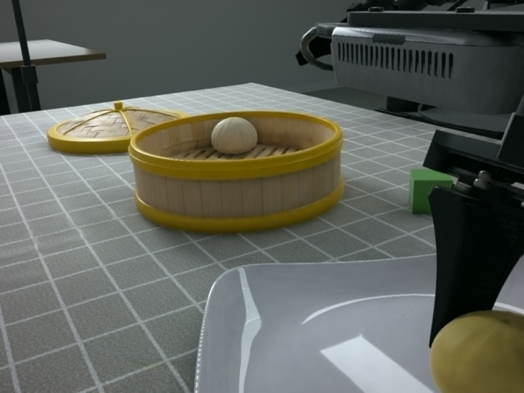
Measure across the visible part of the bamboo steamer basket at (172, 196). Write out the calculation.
True span: about 19.6 cm
Edges: (134, 178), (340, 165)
Span in the image = sqrt((340 - 134)^2 + (178 - 165)^2) = 206 px
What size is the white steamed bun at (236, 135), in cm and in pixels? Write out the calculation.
True span: about 5.2 cm
Edges: (211, 135), (256, 135)
Span in the image = 256 - 211 = 45 px
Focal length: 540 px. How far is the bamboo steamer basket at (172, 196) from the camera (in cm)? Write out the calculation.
Depth = focal length * true span / span in the image = 540 * 19.6 / 206 = 51.4 cm
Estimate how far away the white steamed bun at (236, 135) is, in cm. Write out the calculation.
Depth = focal length * true span / span in the image = 540 * 5.2 / 45 = 62.4 cm
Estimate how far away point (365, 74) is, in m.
0.20
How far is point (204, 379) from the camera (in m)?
0.27
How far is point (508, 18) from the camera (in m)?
0.14
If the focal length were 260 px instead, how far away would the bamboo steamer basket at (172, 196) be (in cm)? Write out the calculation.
Depth = focal length * true span / span in the image = 260 * 19.6 / 206 = 24.7 cm
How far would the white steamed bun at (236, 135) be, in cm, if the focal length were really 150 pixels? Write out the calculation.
Depth = focal length * true span / span in the image = 150 * 5.2 / 45 = 17.3 cm
